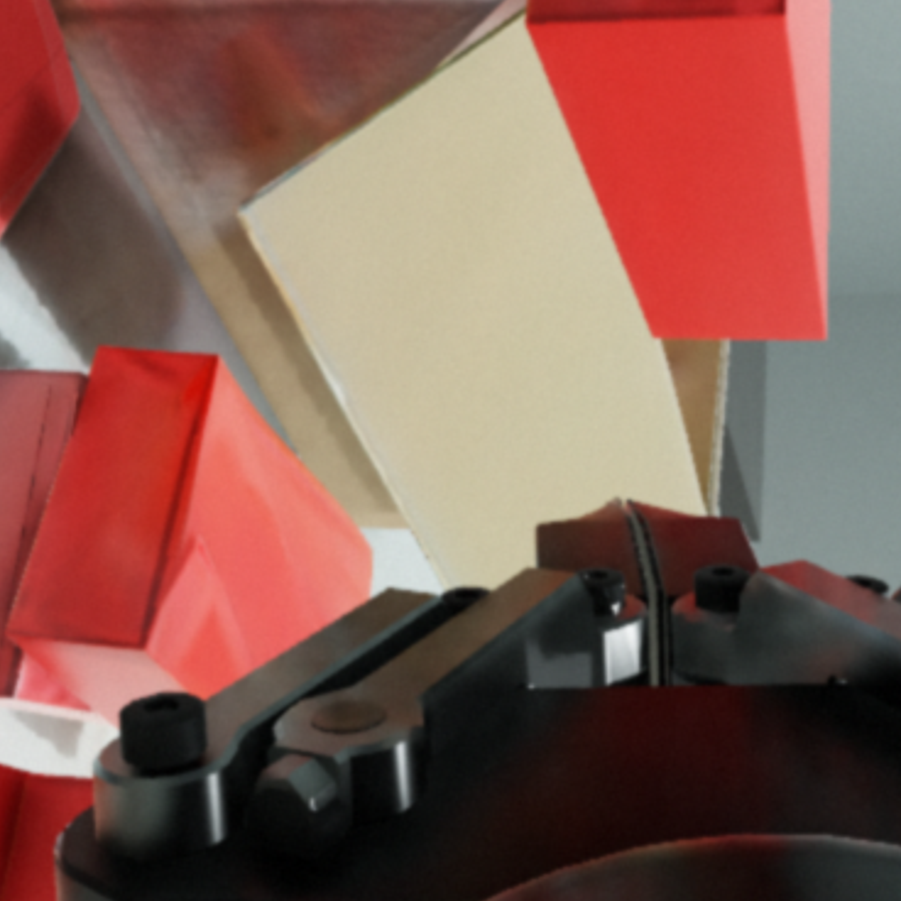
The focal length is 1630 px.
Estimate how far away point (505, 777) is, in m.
0.12
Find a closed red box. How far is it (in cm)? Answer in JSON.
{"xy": [18, 419], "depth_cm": 50.6}
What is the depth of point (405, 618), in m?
0.14
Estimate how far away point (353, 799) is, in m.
0.11
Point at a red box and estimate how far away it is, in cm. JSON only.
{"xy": [725, 160], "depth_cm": 31.4}
